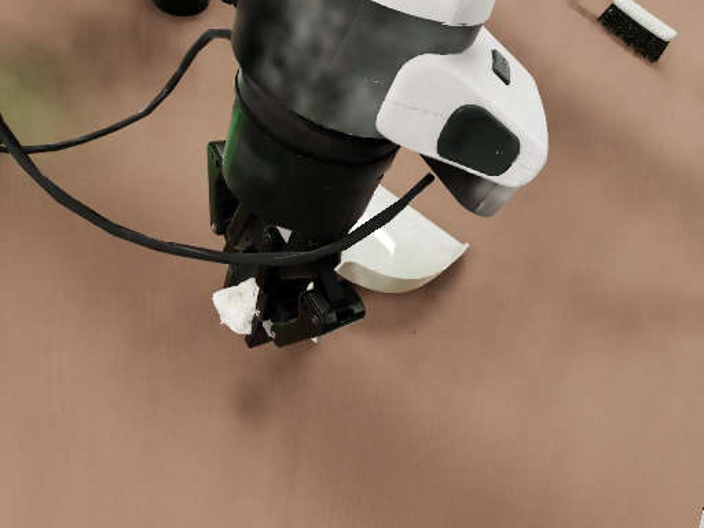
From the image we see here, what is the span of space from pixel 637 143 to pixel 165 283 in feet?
2.633

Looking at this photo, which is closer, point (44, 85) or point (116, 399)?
point (116, 399)

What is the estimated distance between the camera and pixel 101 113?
0.688 m

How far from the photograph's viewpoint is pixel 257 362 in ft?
1.868

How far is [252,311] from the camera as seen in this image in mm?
313

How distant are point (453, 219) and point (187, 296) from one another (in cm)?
37.4

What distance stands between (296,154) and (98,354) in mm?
446

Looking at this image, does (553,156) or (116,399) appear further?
(553,156)

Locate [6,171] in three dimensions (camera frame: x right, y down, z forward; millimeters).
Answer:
(-423, -114, 620)

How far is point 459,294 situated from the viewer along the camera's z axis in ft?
2.176

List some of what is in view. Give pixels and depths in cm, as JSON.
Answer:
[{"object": "white brush", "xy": [652, 43], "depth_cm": 98.4}, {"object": "white crumpled paper", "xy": [235, 300], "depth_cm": 31.7}]

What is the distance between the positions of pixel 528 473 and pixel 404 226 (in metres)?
0.338

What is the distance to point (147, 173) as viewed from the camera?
0.657 metres

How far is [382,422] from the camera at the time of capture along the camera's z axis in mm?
565

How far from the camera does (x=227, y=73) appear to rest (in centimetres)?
76.8

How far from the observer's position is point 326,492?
20.46 inches

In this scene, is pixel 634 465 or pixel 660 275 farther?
pixel 660 275

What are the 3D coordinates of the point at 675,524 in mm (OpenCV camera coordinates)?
(368, 296, 575)
